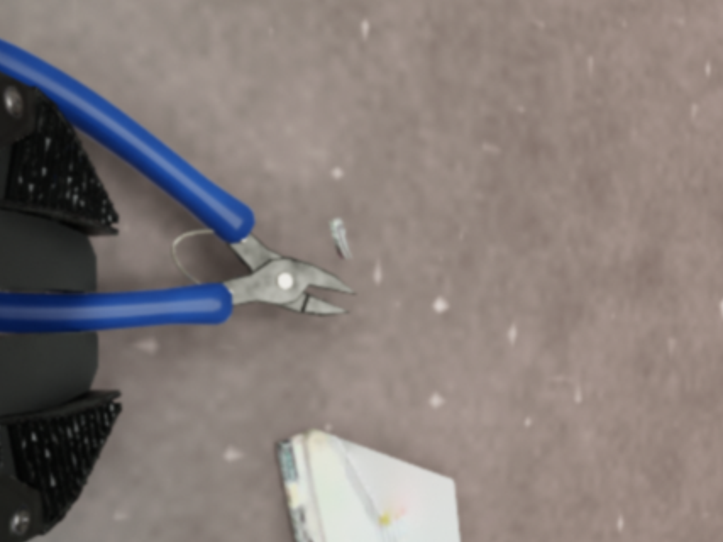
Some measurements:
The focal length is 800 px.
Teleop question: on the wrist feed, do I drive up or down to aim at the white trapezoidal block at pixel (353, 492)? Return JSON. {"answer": "down"}
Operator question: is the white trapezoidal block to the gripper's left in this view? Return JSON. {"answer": false}
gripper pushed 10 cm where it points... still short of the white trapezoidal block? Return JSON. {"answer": false}
